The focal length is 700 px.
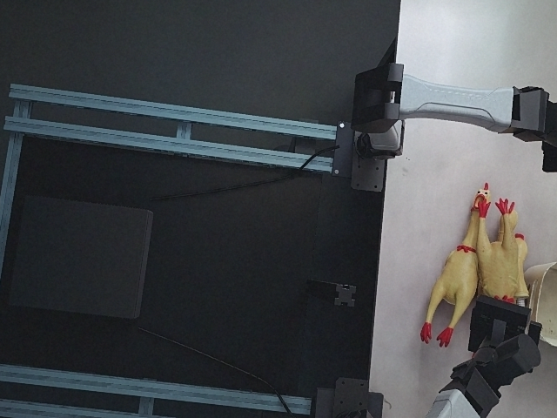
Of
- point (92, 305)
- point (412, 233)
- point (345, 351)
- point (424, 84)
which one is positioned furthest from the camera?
point (345, 351)

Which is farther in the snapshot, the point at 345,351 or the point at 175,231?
the point at 345,351

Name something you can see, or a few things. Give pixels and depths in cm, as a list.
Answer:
- yellow rubber chicken (505, 259): 143.7 cm

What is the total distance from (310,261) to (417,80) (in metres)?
0.574

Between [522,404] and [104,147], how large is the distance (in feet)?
3.547

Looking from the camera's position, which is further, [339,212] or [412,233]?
[339,212]

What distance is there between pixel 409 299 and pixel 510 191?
1.105 ft

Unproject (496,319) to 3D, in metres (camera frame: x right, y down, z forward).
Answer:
(0.383, 0.193, 1.216)

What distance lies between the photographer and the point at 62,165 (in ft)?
5.053

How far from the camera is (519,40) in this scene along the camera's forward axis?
159.6cm

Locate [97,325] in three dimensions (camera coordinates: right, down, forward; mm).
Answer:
(-391, 251, 1514)

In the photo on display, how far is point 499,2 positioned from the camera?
1602 mm

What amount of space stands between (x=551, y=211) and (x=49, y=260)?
3.616 ft

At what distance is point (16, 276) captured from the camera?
144.8 cm

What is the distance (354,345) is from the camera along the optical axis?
6.618ft

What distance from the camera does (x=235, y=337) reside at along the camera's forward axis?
1524mm

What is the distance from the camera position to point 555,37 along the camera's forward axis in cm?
160.1

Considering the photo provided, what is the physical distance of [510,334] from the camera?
1.248m
